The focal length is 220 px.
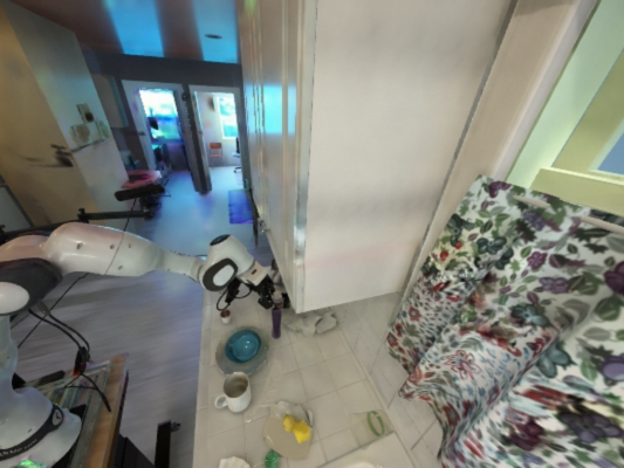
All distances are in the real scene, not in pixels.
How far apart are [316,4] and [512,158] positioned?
361mm

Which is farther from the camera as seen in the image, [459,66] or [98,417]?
[98,417]

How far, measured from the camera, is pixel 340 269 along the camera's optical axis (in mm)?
498

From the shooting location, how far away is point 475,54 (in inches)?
14.13

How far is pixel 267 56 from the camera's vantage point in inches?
17.24

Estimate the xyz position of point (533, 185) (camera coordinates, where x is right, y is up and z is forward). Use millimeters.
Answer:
(389, 85, 415)

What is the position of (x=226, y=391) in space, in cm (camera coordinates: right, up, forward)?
(-29.9, -54.2, 73.2)

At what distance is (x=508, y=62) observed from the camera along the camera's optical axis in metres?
0.332

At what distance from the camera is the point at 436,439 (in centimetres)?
58.7

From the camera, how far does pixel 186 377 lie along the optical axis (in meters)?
1.611

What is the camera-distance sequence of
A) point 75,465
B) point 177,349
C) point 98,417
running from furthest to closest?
point 177,349
point 98,417
point 75,465

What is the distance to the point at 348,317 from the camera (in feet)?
3.192

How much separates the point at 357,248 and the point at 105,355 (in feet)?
7.770

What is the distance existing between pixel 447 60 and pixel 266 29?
1.083 feet

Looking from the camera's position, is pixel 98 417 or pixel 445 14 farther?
pixel 98 417

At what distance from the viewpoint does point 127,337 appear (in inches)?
72.00

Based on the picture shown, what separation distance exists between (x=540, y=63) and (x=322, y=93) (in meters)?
0.281
